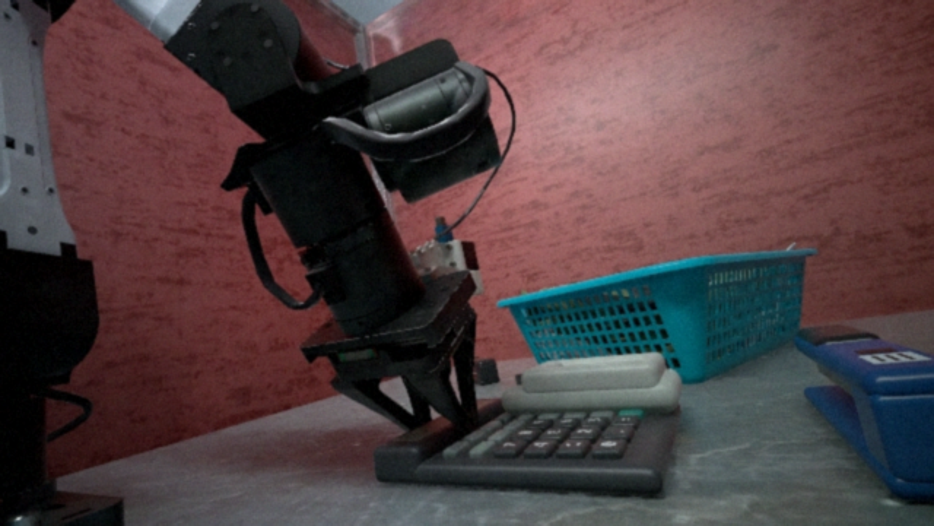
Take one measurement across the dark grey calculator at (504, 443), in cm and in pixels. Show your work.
Actual size ~ 15.7 cm
Edges: (392, 439), (672, 450)
Size in pixels = sqrt((672 - 392)**2 + (450 - 439)**2) = 280 px
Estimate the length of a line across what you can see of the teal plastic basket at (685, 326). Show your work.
Actual size ~ 33.0 cm
Edges: (531, 350), (802, 301)
Size in pixels = sqrt((802 - 531)**2 + (350 - 301)**2) = 275 px
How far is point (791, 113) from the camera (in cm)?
68.9
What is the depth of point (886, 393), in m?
0.144
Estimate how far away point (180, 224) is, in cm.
65.5
